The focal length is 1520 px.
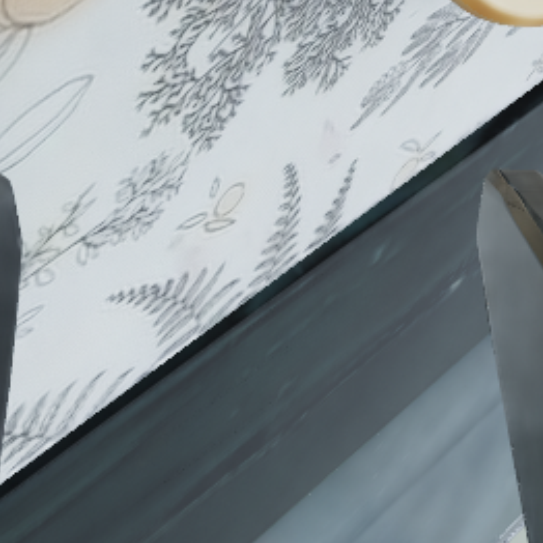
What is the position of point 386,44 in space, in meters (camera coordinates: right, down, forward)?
(0.020, -0.040, 0.268)

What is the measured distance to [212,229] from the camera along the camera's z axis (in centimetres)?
25.9

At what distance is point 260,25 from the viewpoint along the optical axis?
22.5 centimetres

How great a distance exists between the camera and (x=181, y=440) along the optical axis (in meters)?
0.32

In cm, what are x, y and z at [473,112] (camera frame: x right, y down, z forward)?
(4.4, -3.5, 33.2)

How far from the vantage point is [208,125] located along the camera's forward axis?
0.763ft

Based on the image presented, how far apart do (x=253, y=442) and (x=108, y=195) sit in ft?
0.50

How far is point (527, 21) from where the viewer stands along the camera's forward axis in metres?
0.22

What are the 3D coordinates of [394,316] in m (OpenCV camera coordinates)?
(0.031, 0.011, 0.388)

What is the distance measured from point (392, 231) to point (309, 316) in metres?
0.03

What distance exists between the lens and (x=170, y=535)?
0.36 metres

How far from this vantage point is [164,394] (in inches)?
11.76

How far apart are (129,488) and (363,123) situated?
92 mm

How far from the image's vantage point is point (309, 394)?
1.225 feet

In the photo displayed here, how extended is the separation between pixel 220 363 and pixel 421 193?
0.07 meters

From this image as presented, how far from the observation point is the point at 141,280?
0.25 metres
